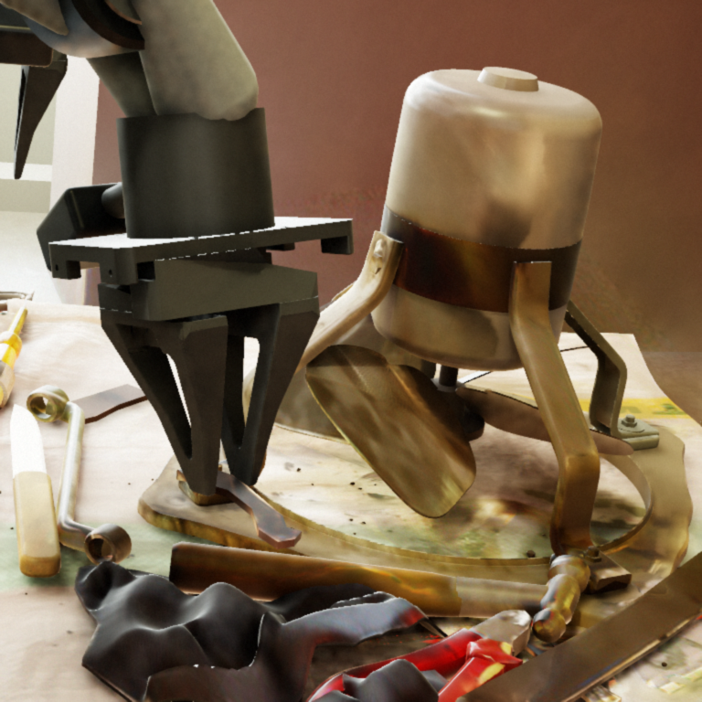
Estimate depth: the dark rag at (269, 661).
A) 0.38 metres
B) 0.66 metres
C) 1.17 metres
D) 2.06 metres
B
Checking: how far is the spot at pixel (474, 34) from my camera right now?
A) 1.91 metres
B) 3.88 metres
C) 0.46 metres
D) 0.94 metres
A
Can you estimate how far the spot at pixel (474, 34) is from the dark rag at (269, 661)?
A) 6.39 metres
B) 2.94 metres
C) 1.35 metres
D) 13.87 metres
C
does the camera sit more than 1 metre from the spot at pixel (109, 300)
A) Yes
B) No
B
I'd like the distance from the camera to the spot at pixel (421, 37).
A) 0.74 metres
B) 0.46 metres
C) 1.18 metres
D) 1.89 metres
D
